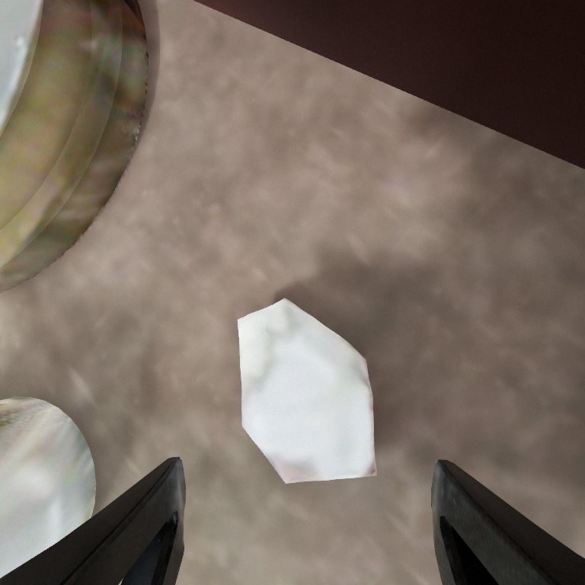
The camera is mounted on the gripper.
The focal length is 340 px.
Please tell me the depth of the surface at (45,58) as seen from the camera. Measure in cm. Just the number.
12.2
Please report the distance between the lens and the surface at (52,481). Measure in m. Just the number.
0.131
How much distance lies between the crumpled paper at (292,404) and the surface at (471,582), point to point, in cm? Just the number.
5.6
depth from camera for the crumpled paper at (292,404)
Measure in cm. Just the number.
10.3
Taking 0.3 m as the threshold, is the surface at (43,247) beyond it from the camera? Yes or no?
no
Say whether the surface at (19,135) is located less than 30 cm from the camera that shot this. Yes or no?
yes
